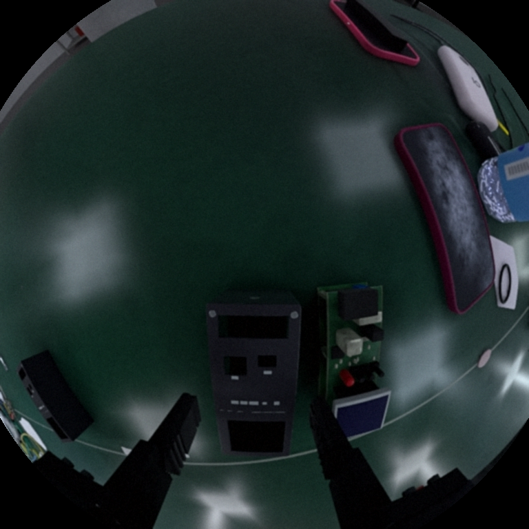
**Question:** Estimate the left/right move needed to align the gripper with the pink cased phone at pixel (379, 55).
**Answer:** 12.7 cm right

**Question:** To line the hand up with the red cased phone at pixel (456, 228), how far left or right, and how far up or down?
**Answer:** 15.7 cm right / 9.5 cm up

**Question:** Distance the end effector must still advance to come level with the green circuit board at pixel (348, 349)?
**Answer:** approx. 0.9 cm

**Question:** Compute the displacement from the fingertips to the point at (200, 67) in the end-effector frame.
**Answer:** 5.2 cm left / 24.3 cm up / 5.1 cm forward

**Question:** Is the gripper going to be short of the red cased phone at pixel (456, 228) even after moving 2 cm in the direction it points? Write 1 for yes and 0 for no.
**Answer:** 1

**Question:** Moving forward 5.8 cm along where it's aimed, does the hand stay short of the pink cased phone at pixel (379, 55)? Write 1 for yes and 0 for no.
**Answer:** 0

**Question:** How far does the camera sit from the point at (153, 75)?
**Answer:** approx. 12.4 cm

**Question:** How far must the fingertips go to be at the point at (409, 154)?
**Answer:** approx. 18.9 cm

